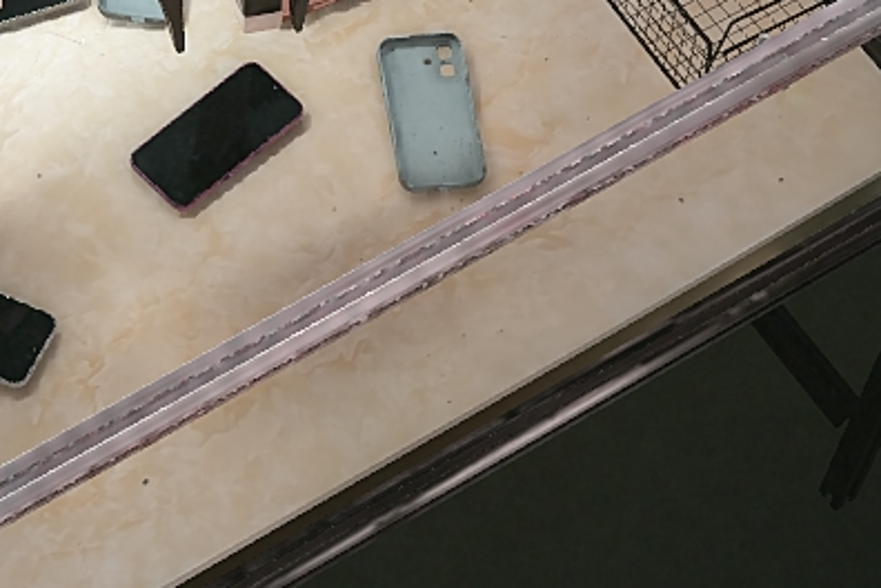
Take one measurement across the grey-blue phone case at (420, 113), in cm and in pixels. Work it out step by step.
Real size ≈ 7.5 cm
Opposite edges: (388, 120), (473, 104)
Apparent size = √((473 - 388)² + (120 - 104)²) = 86 px
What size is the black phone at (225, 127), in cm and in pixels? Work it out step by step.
Real size ≈ 14.8 cm
Opposite edges: (151, 188), (280, 84)
Apparent size = √((280 - 151)² + (188 - 84)²) = 166 px
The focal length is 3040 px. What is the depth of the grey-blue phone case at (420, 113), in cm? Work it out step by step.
Depth = focal length · real size / apparent size = 3040 · 7.5 / 86 = 265.1 cm
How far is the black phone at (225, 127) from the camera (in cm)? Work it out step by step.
Depth = focal length · real size / apparent size = 3040 · 14.8 / 166 = 271.0 cm
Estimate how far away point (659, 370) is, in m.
2.528
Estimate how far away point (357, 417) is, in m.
2.461
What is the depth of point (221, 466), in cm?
243.5
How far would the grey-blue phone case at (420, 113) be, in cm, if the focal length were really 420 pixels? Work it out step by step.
Depth = focal length · real size / apparent size = 420 · 7.5 / 86 = 36.6 cm
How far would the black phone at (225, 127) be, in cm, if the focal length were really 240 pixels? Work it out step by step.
Depth = focal length · real size / apparent size = 240 · 14.8 / 166 = 21.4 cm
